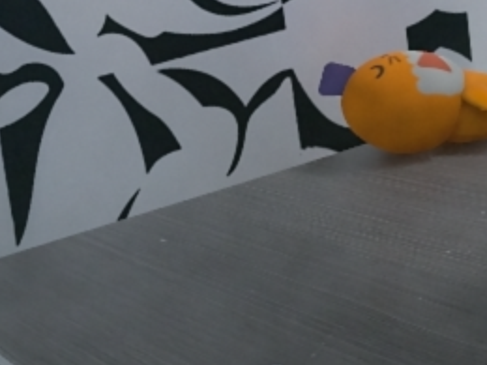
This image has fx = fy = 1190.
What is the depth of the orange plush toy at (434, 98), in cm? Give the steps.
Physical size: about 8.9 cm
Opposite edges: (427, 52), (442, 141)
Size in the image = sqrt((442 - 427)^2 + (141 - 52)^2) = 90 px
Depth = focal length * physical size / size in the image = 1190 * 8.9 / 90 = 117.7 cm
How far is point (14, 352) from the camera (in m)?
0.81
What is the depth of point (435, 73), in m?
1.16
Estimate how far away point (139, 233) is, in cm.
104.6
